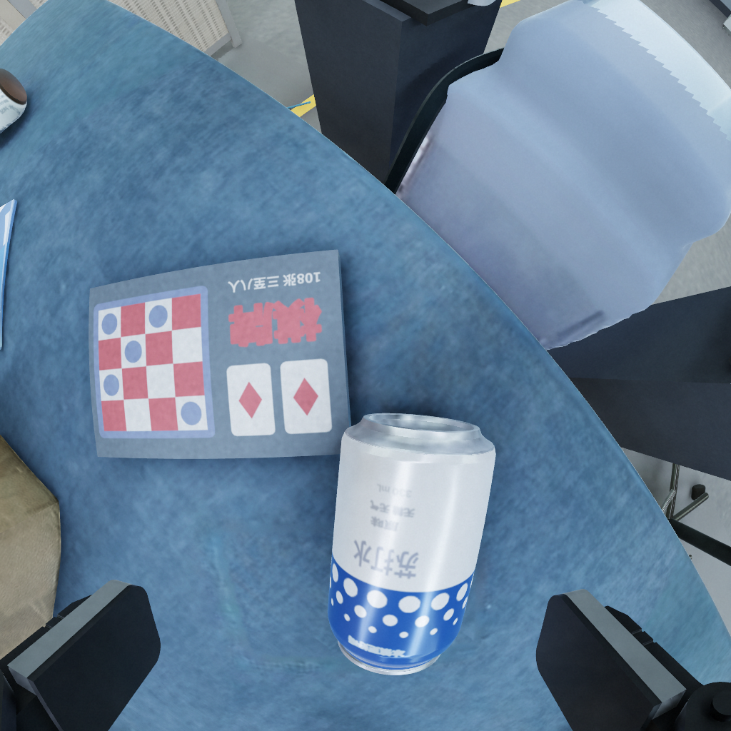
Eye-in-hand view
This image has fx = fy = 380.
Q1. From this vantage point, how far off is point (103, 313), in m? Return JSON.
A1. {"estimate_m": 0.172}

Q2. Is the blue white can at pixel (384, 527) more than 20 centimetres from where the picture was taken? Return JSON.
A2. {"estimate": false}

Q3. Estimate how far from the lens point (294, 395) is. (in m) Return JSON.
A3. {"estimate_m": 0.170}

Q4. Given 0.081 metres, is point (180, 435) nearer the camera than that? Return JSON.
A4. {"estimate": false}

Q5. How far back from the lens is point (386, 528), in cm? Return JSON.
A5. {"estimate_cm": 12.4}

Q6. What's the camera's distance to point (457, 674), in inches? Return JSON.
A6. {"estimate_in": 7.3}

